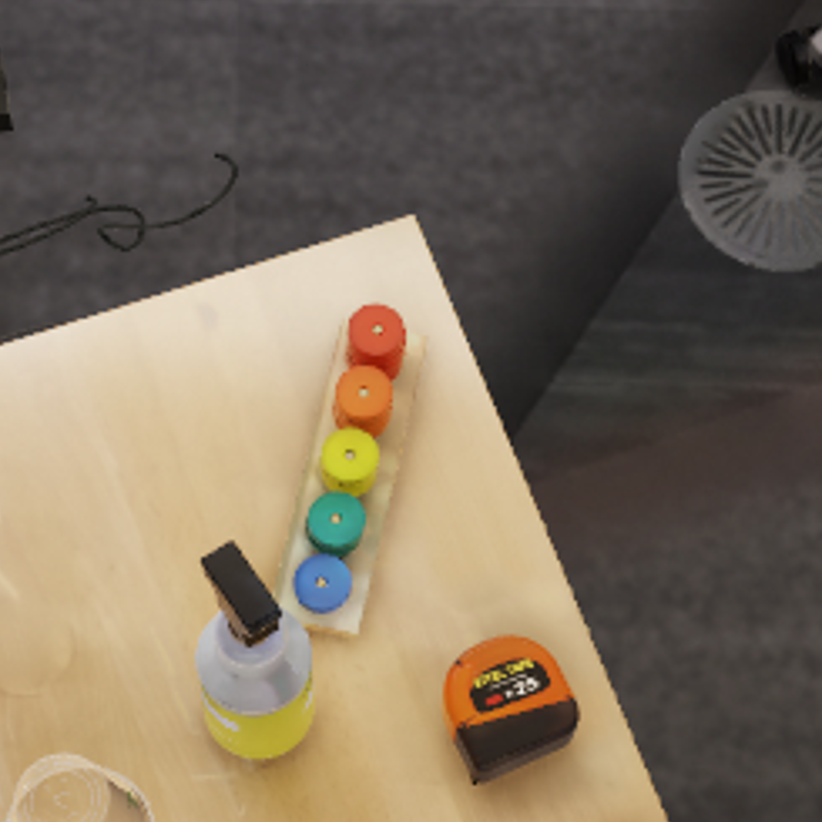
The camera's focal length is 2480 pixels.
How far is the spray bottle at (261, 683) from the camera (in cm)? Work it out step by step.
Actual size ≈ 6.4 cm
Edges: (201, 686), (311, 681)
Size in pixels = √((311 − 201)² + (686 − 681)²) = 110 px
Depth = focal length × actual size / size in pixels = 2480 × 6.4 / 110 = 144.3 cm
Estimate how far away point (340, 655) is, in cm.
160.3
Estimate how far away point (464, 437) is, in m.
1.67
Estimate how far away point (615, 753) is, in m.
1.60
